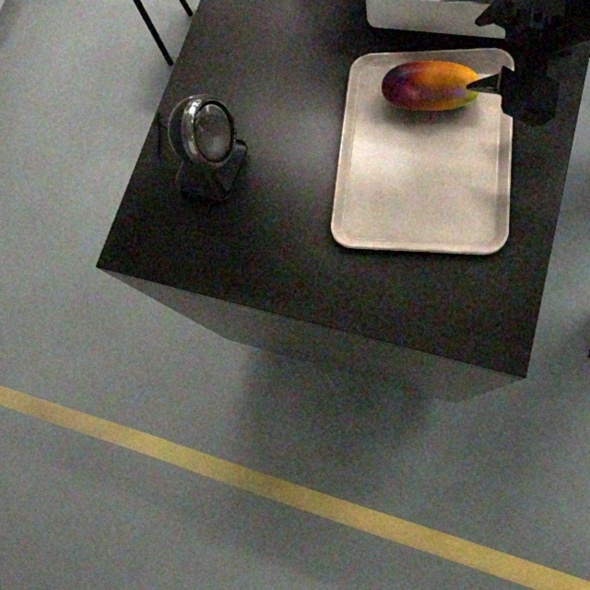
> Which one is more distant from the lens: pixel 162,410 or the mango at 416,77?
pixel 162,410
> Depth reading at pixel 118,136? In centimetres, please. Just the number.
183.7
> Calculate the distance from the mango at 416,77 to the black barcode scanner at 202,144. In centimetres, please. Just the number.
30.3
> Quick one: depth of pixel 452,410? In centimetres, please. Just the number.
136.2
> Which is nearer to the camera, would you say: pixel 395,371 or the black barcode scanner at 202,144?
black barcode scanner at 202,144
